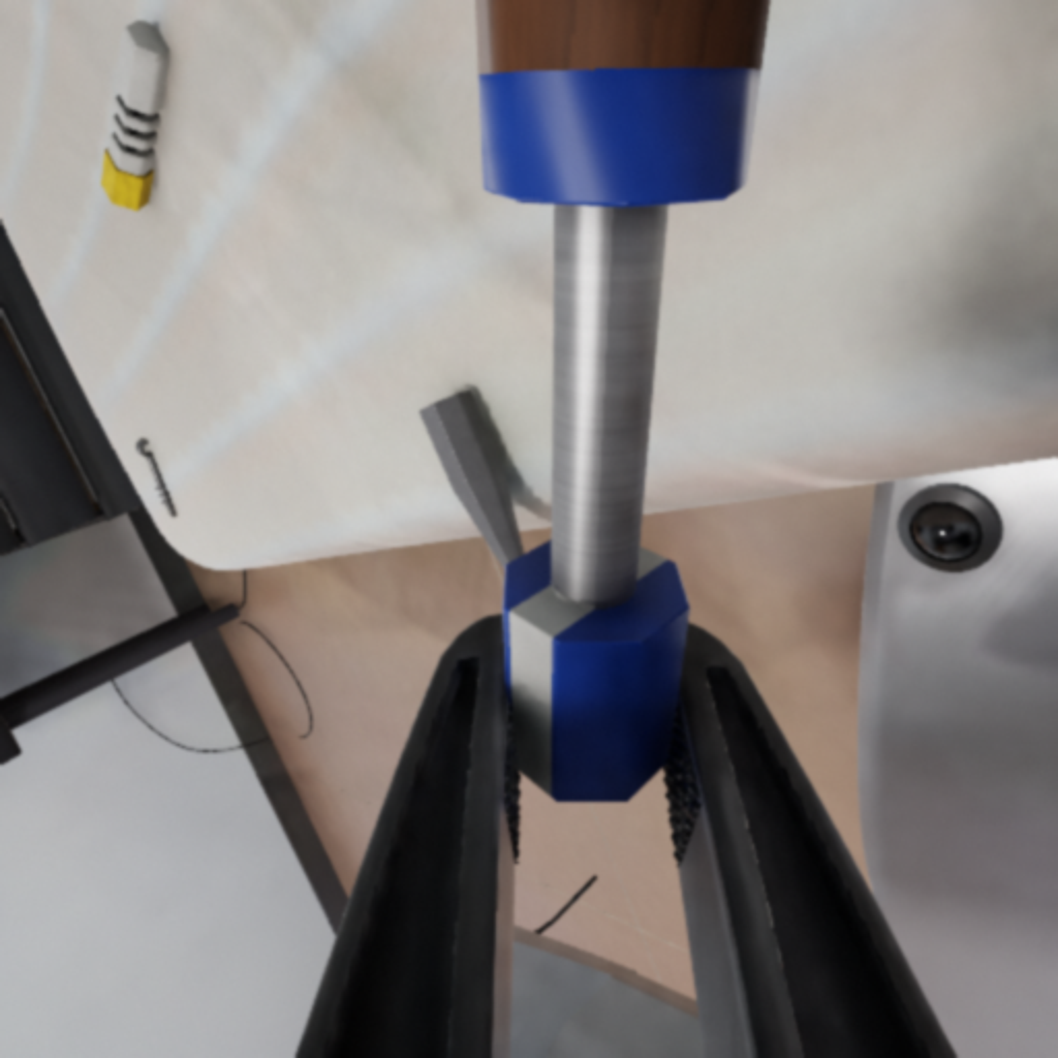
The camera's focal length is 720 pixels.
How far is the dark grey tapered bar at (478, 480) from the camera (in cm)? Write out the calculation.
Physical size ≈ 1.9 cm
Edge pixels: (453, 491), (503, 470)
Size in pixels = √((503 - 453)² + (491 - 470)²) = 54 px
Distance from the camera = focal length × physical size / size in pixels = 720 × 1.9 / 54 = 25.3 cm
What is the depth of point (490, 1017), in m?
0.052
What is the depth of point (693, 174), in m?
0.048
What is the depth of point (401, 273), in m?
0.252
